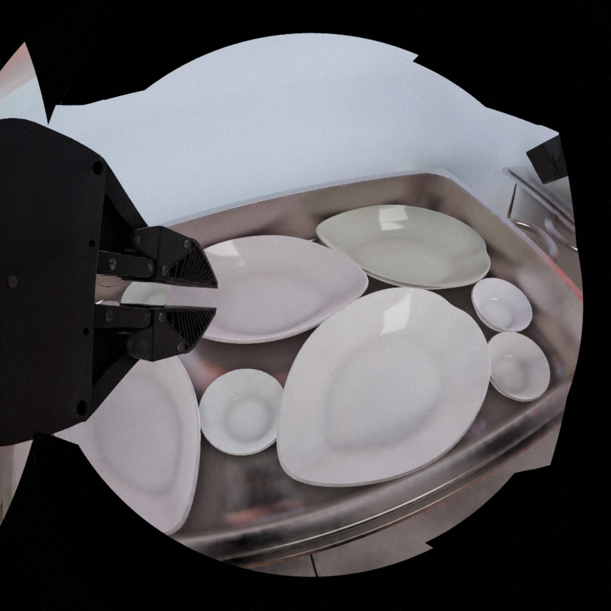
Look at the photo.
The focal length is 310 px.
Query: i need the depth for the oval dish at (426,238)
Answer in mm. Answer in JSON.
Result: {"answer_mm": 363}
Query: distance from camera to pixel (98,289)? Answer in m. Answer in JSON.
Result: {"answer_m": 0.32}
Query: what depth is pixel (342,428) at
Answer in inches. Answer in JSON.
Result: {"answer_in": 9}
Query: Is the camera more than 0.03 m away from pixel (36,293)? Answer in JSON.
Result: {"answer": true}
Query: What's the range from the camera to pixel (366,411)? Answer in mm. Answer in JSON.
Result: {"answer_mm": 232}
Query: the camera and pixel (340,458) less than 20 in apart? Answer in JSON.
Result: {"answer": true}
